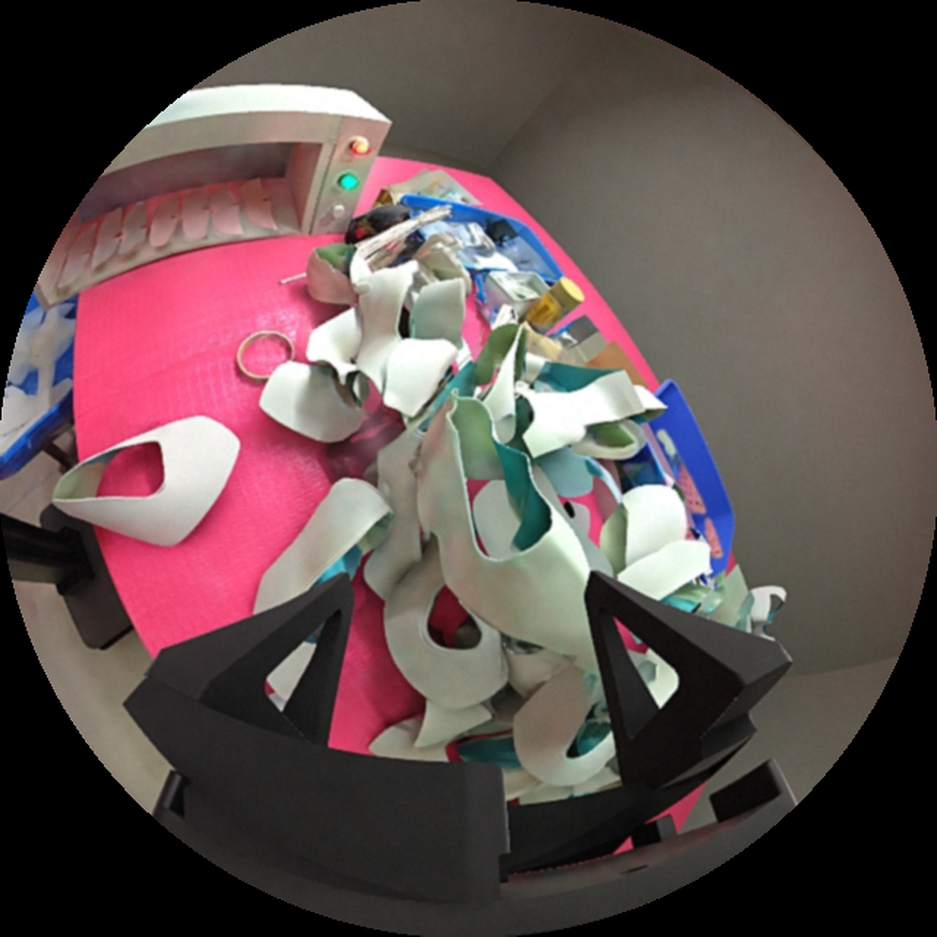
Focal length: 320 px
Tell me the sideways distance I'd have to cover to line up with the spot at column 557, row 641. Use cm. right: 6 cm
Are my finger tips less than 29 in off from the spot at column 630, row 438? yes
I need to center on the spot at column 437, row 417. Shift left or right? left
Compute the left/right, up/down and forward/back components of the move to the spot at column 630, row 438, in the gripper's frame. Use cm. right: 24 cm / down: 3 cm / forward: 32 cm
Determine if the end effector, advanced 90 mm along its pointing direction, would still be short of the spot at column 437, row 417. yes
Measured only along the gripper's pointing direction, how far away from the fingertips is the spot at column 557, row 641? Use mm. around 56 mm
